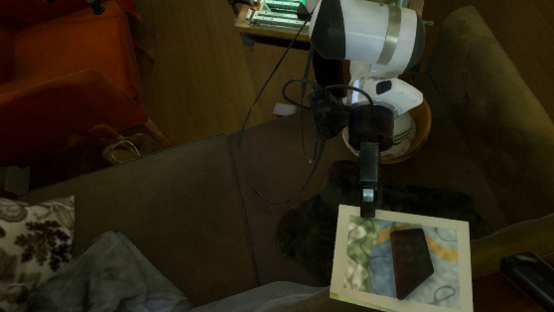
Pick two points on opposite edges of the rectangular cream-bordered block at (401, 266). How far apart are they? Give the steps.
Real span ≈ 18.6 cm
Opposite edges: (333, 257), (471, 276)
Span in pixels = √((471 − 333)² + (276 − 257)²) = 139 px
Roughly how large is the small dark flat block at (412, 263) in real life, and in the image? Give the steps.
Real span ≈ 7.7 cm
Opposite edges: (409, 229), (415, 289)
Span in pixels = √((415 − 409)² + (289 − 229)²) = 60 px
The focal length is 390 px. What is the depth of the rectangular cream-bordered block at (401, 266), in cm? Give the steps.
Distance = focal length × real span ÷ span in pixels = 390 × 18.6 ÷ 139 = 52.2 cm
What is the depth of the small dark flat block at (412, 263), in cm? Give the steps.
Distance = focal length × real span ÷ span in pixels = 390 × 7.7 ÷ 60 = 50.0 cm
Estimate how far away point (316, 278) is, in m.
1.207
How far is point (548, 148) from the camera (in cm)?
103.1
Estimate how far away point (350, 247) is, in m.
0.561
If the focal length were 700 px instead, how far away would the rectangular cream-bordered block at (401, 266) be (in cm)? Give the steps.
Distance = focal length × real span ÷ span in pixels = 700 × 18.6 ÷ 139 = 93.7 cm
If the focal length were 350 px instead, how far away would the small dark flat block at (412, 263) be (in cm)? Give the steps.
Distance = focal length × real span ÷ span in pixels = 350 × 7.7 ÷ 60 = 44.9 cm
